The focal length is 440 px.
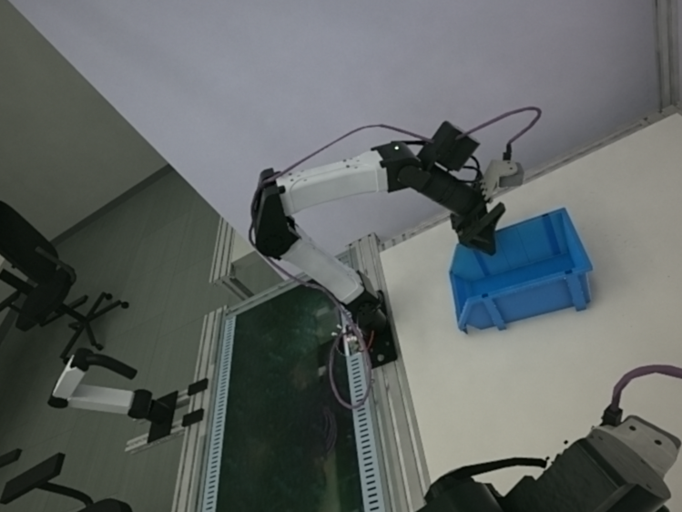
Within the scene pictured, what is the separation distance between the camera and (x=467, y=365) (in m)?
0.838

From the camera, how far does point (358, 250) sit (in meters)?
1.222

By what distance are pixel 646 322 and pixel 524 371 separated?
0.204m

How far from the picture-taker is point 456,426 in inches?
30.50

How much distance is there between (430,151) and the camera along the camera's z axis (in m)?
0.765

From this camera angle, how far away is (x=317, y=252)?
82.2 centimetres

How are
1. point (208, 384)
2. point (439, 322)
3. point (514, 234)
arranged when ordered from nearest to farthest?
point (514, 234) → point (439, 322) → point (208, 384)

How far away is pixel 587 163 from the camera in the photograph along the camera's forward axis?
39.42 inches

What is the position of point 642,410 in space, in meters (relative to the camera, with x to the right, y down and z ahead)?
(0.442, 0.227, 0.656)

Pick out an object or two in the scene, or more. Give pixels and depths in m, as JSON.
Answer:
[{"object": "blue bin", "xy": [533, 265], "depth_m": 0.901}]

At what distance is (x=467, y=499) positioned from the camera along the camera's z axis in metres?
0.302

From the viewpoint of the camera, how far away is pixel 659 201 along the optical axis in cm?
85.6

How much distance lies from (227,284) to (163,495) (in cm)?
121.0

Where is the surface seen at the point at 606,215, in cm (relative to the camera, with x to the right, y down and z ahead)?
(52.5, -7.9, 89.4)

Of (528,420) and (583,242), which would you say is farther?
(583,242)

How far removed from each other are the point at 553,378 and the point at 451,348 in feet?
0.629

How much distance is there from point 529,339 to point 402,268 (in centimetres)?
35.8

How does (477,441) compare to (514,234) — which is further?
(514,234)
